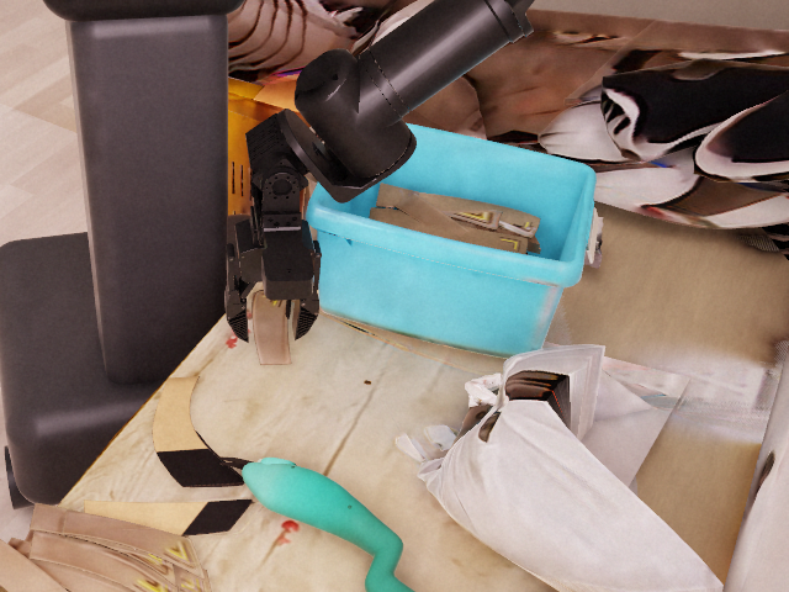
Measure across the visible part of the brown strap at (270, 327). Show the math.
True span ≈ 4.2 cm
Endpoints: (253, 327), (288, 327)
Span in pixels = 288 - 253 = 35 px
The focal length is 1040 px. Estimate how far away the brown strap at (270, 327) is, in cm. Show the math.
Depth = focal length · true span / span in pixels = 1040 · 4.2 / 35 = 124.8 cm
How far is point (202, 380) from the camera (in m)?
1.16
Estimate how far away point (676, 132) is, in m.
1.49
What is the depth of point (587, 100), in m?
1.57
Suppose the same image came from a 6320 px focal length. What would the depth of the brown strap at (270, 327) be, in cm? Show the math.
Depth = focal length · true span / span in pixels = 6320 · 4.2 / 35 = 758.4 cm
